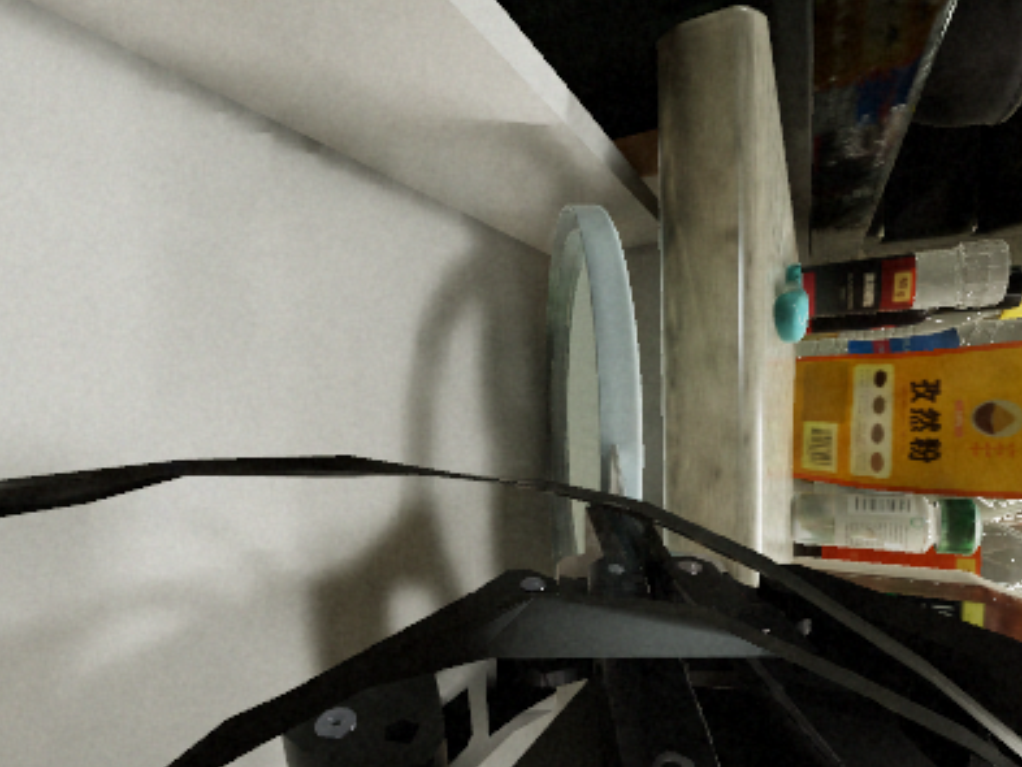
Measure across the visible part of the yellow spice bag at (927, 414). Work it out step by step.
Real size ≈ 11.4 cm
Edge pixels: (927, 351), (927, 494)
Size in pixels = 494 − 351 = 143 px
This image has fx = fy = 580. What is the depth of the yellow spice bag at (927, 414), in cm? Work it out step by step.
Distance from the camera = focal length × real size / size in pixels = 580 × 11.4 / 143 = 46.2 cm
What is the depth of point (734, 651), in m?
0.070
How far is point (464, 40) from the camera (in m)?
0.141
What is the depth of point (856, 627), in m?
0.077
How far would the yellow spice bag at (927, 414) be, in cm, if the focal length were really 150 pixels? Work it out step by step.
Distance from the camera = focal length × real size / size in pixels = 150 × 11.4 / 143 = 12.0 cm
